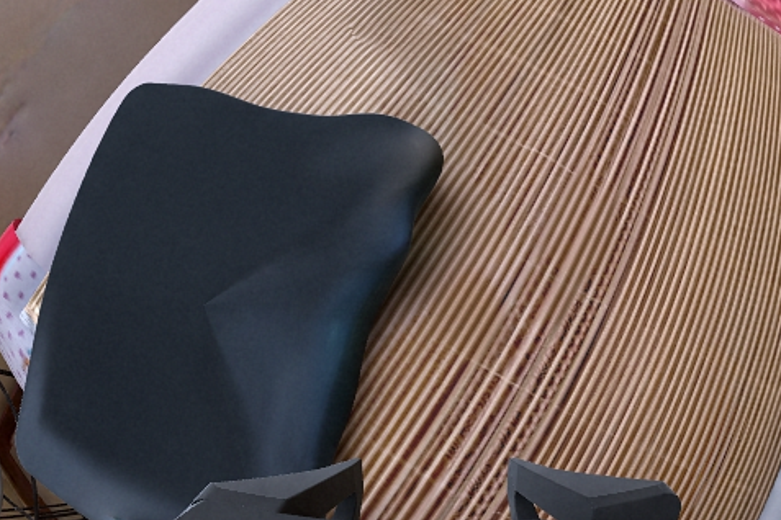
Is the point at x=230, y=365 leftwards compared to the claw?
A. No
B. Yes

B

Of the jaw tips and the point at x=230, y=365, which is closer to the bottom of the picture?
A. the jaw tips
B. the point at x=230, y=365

A

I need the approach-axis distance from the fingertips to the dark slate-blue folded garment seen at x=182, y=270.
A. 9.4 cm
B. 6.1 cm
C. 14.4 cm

A

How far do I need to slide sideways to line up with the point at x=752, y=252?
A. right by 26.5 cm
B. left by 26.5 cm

A

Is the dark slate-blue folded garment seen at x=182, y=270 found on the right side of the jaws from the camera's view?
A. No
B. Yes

A

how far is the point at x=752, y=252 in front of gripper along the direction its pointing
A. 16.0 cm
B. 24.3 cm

A

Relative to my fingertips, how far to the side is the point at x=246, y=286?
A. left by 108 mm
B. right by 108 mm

A

